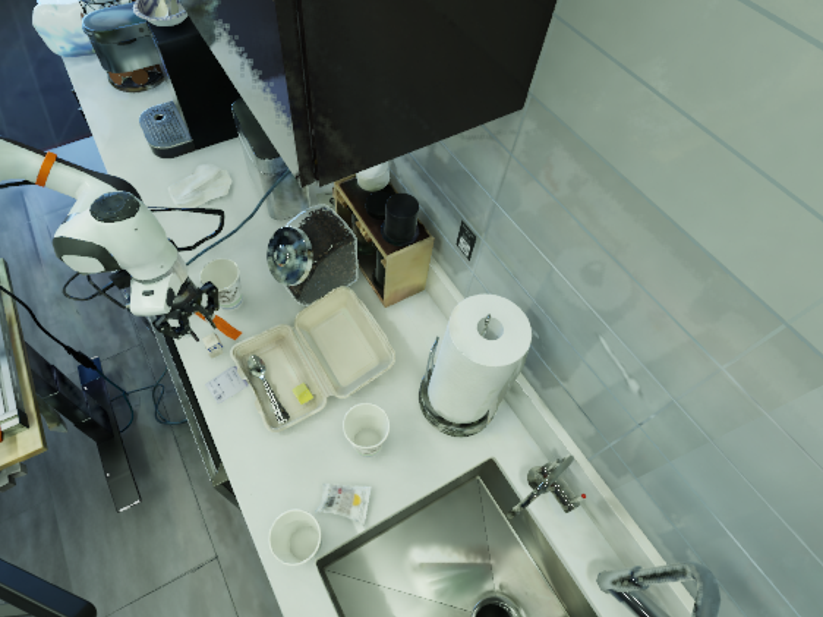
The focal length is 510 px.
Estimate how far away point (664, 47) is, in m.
0.50
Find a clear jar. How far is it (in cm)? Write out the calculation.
Location: (333, 244)
Edges: (320, 205), (320, 297)
Size in the image = 297 - 205 = 92 px
Actual size ≈ 21.1 cm
Depth = focal length · actual size / size in the image = 510 · 21.1 / 92 = 117.0 cm
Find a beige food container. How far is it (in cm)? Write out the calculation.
Location: (321, 358)
Edges: (253, 391), (377, 323)
Size in the image = √((377 - 253)² + (391 - 323)²) = 141 px
Actual size ≈ 31.3 cm
Depth = focal length · actual size / size in the image = 510 · 31.3 / 141 = 113.2 cm
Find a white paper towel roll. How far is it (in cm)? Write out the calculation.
Location: (469, 386)
Edges: (440, 348), (519, 373)
Size in the image = √((519 - 440)² + (373 - 348)²) = 83 px
Actual size ≈ 13.8 cm
Depth = focal length · actual size / size in the image = 510 · 13.8 / 83 = 84.8 cm
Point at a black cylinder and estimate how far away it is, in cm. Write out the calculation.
Location: (397, 211)
Edges: (399, 193), (399, 245)
Size in the image = 245 - 193 = 52 px
Actual size ≈ 11.0 cm
Depth = focal length · actual size / size in the image = 510 · 11.0 / 52 = 107.9 cm
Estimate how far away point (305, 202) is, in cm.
135.9
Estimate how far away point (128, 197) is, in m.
0.78
